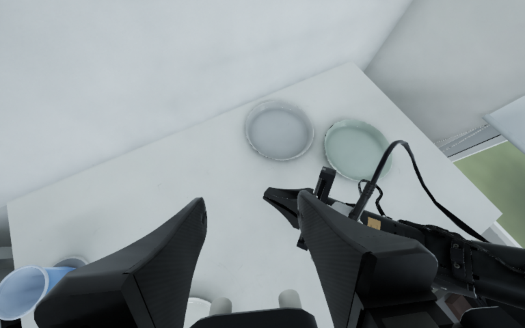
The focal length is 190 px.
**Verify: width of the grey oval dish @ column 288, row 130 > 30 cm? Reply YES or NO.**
NO

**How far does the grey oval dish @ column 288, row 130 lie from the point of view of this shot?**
52.0 cm

